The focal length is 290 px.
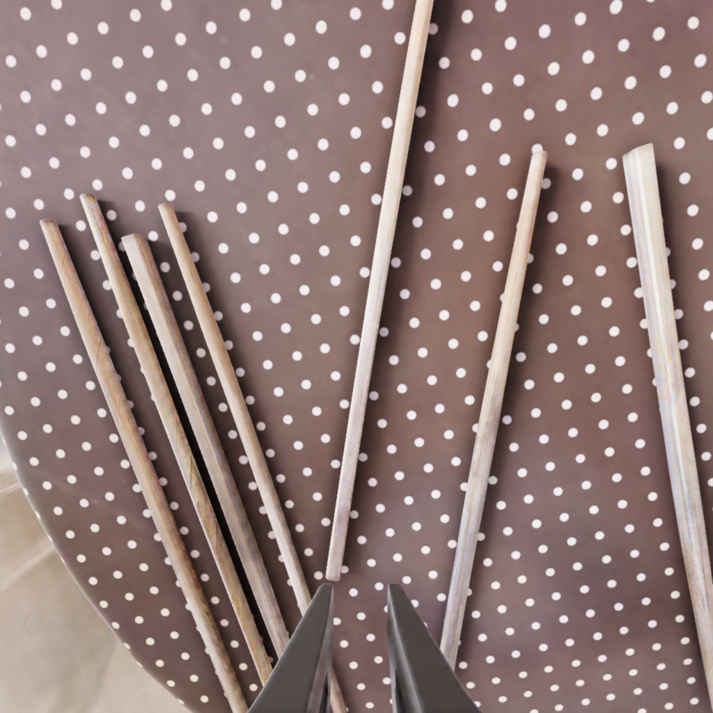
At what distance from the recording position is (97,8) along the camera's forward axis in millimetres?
103

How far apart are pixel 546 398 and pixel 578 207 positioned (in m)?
0.07

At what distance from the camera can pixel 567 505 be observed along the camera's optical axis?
0.407ft

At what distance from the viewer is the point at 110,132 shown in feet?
0.36

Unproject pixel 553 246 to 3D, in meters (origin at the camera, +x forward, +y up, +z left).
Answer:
(0.111, 0.041, -0.074)

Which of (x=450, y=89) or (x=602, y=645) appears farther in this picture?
(x=602, y=645)

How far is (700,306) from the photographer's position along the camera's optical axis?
112 mm

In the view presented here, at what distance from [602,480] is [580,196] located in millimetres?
113

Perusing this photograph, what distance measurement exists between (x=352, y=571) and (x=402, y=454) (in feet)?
0.19

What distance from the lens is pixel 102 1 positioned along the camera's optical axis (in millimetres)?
103

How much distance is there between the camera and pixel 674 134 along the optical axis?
10.5cm

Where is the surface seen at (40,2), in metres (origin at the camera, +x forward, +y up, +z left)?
(0.103, 0.124, 0.111)

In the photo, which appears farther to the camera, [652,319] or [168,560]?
[168,560]

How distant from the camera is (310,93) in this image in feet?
0.35

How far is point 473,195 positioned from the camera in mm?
109

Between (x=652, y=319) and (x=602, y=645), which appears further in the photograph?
(x=602, y=645)

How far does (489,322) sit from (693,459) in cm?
9.5
